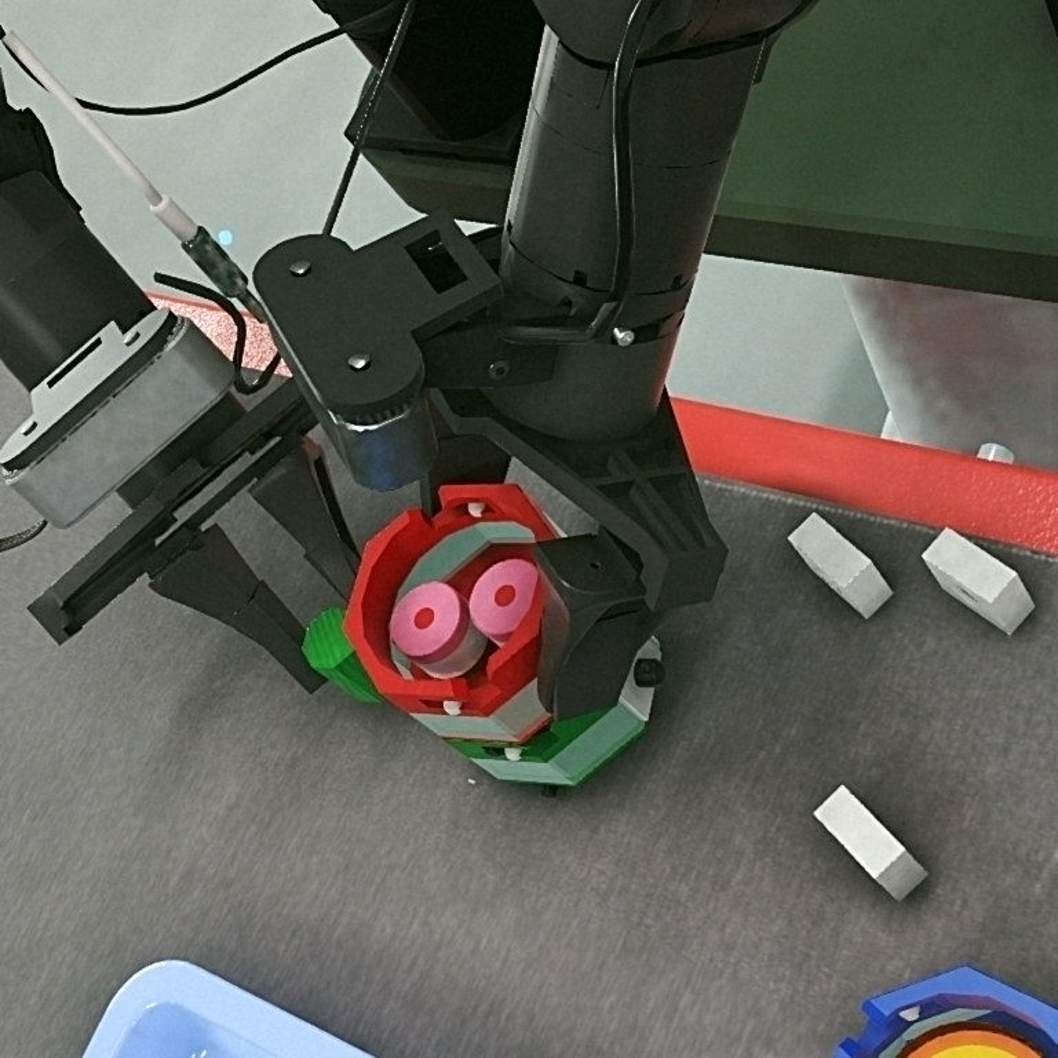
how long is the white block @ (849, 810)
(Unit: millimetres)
roughly 39 millimetres
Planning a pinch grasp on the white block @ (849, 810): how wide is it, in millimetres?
roughly 13 millimetres
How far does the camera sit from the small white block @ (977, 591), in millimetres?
roughly 554 millimetres
